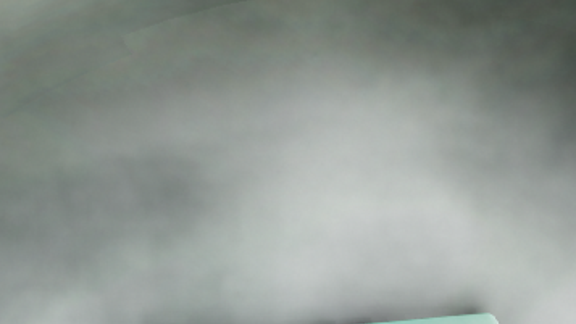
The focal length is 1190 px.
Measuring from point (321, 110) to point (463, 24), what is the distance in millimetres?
17

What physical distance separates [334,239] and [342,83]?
0.062 feet

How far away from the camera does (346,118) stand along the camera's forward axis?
0.401 ft

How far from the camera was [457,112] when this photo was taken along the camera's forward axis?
0.123 meters

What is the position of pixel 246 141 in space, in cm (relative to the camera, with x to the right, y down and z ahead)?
(-0.4, -0.2, 12.2)

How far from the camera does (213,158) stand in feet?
0.402

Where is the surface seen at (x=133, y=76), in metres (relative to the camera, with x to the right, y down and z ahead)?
(-0.015, -0.008, 0.113)

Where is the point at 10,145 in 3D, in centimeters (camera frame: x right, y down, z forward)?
(-2.7, -0.2, 11.4)

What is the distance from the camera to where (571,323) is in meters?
0.134

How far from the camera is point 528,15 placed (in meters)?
0.113

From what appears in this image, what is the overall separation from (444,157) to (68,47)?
0.138 ft

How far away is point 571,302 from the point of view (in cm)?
13.4

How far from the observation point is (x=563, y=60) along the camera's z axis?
0.117m

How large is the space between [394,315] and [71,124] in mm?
43

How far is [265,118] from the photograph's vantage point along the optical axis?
121mm

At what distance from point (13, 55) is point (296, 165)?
34 mm

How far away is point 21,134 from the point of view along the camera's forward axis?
0.372ft
